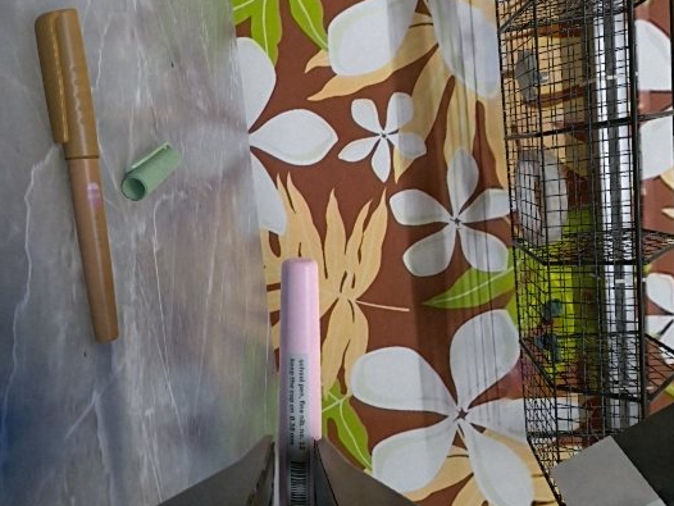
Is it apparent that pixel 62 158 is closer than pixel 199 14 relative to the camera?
Yes

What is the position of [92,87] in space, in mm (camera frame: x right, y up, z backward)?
(-113, 77, -212)

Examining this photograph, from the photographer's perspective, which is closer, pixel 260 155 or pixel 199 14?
pixel 199 14

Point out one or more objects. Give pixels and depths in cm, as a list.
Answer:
- pink pen (304, 333): 12.7 cm
- black wire basket (643, 399): 40.7 cm
- brown pen (59, 92): 17.3 cm

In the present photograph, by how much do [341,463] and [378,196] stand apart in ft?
1.526

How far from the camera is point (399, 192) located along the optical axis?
1.833 feet

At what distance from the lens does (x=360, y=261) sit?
575 mm

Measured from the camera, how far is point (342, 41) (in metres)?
0.530

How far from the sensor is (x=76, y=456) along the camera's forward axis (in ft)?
0.603

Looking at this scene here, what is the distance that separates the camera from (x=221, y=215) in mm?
405

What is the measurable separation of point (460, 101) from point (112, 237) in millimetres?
428

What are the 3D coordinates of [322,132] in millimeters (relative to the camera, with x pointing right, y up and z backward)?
(-19, 141, -549)

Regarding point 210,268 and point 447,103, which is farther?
point 447,103

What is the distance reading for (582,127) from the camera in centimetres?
38.9

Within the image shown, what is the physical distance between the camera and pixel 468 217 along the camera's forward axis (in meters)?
0.560

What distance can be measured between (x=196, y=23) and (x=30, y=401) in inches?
12.77

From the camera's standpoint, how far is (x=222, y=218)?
0.409 meters

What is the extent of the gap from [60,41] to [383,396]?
1.712 feet
